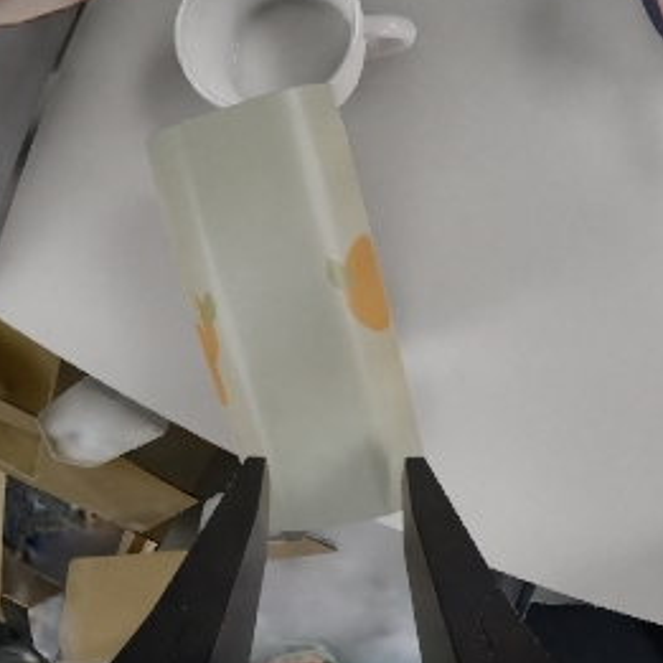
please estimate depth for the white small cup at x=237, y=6 Close to 194 mm.
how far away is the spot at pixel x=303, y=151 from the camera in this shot That's 116 mm.
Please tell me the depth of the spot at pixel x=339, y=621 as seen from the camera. 647 mm, roughly.
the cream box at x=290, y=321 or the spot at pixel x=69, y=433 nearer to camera The cream box at x=290, y=321 is closer to the camera.
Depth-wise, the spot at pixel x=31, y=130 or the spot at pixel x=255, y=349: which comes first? Closer: the spot at pixel x=255, y=349
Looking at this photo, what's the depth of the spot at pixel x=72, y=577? It's roughly 781 mm from the lens.
